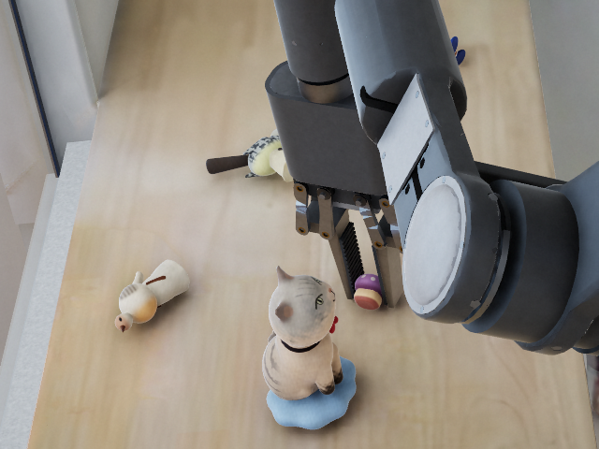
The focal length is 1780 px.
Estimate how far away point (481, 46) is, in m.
1.610
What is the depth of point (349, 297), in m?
1.343
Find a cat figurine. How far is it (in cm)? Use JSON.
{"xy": [299, 320], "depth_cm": 117.9}
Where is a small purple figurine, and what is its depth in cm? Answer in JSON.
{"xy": [372, 299], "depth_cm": 132.2}
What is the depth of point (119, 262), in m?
1.426
